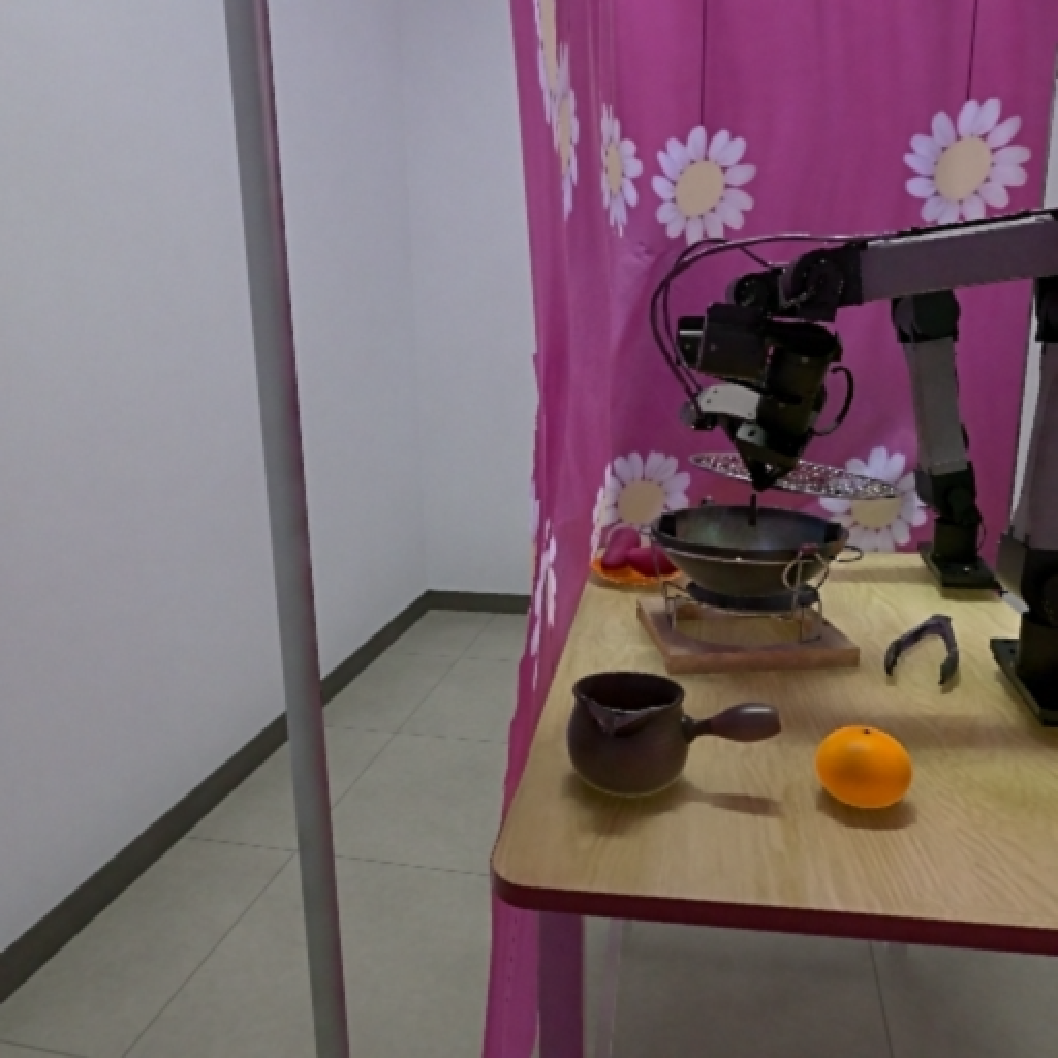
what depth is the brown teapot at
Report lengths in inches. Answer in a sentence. The brown teapot sits about 29 inches away.
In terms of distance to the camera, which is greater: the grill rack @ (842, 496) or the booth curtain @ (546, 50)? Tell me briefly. Probably the grill rack.
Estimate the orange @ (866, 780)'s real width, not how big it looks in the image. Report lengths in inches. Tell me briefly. Approximately 3 inches.
